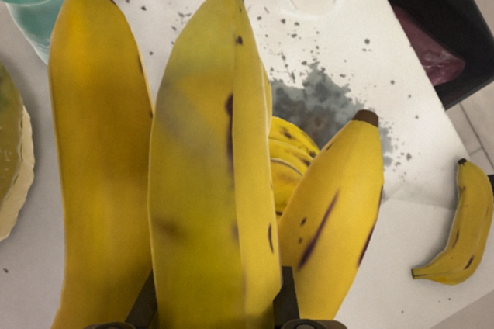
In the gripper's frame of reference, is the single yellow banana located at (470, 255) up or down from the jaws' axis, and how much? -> down: 0.127 meters
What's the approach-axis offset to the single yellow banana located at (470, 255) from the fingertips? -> 0.337 meters
